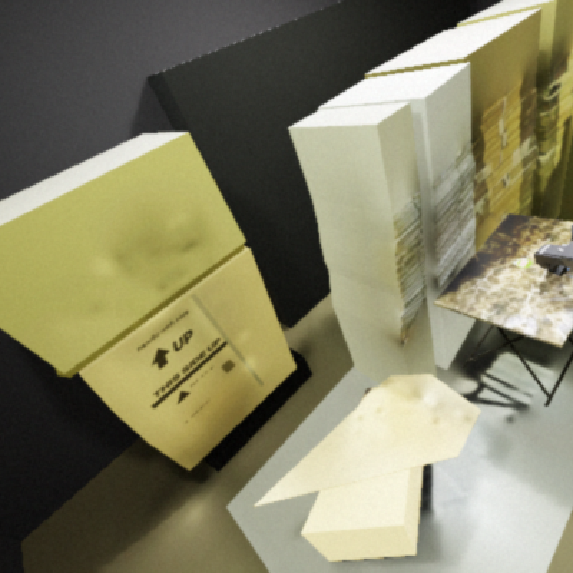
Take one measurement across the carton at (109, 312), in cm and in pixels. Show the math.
Actual size ≈ 166.5 cm
Endpoints: (44, 180), (189, 471)
Size in the image = sqrt((189 - 44)^2 + (471 - 180)^2) = 325 px
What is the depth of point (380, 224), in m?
1.476
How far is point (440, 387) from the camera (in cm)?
169.9
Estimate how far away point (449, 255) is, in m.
1.828
